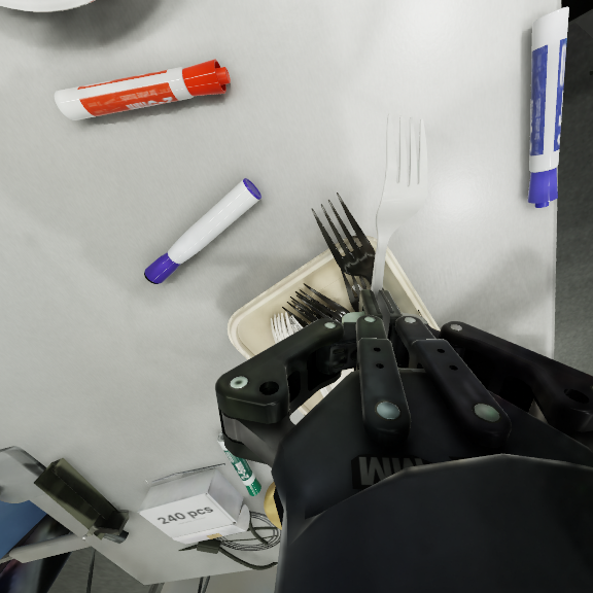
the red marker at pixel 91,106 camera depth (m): 0.197
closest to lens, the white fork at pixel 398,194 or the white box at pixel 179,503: white fork
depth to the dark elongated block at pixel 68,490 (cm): 41.0
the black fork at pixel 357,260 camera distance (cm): 20.4
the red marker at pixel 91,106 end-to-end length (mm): 91
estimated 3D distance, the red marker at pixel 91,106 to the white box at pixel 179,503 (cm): 45.0
